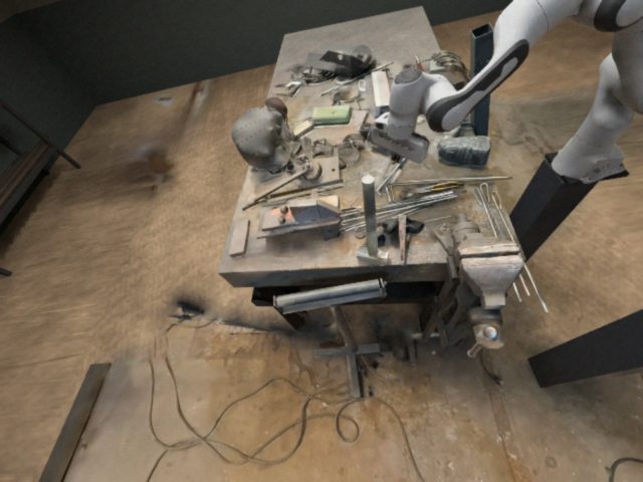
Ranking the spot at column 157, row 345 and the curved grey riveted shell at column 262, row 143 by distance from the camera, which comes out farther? the spot at column 157, row 345
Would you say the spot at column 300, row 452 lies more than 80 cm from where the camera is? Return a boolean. true
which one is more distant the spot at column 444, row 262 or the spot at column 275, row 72 the spot at column 275, row 72
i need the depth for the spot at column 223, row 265 107 cm
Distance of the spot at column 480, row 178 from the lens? 106 cm
